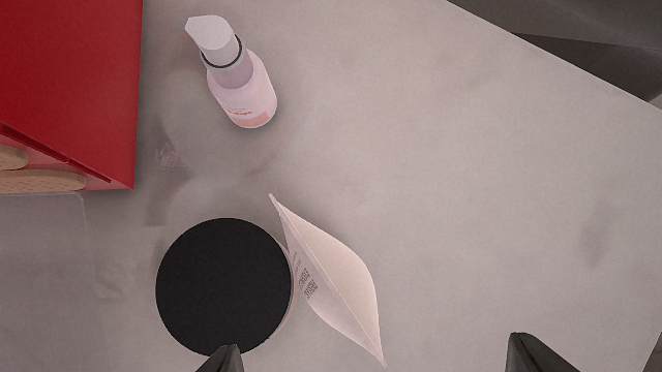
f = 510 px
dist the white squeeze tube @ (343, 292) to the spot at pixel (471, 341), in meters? 0.177 m
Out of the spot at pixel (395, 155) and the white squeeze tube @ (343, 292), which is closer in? The white squeeze tube @ (343, 292)
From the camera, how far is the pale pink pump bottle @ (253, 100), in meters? 0.324 m
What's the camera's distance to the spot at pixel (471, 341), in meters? 0.333 m
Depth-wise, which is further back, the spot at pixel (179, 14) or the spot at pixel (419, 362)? The spot at pixel (179, 14)
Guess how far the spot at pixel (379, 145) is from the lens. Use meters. 0.363 m
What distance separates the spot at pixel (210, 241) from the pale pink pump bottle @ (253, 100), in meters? 0.092 m
